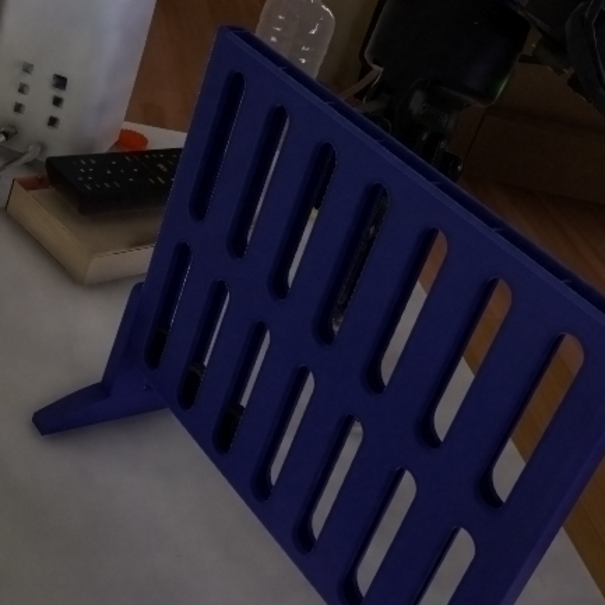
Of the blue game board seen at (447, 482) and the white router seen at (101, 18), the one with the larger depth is the white router.
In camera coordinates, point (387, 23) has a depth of 21.1 inches.
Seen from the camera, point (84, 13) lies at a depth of 29.6 inches.
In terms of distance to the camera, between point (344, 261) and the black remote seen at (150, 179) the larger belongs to the black remote seen at (150, 179).
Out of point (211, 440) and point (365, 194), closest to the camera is point (365, 194).
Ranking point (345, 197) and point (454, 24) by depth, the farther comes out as point (454, 24).
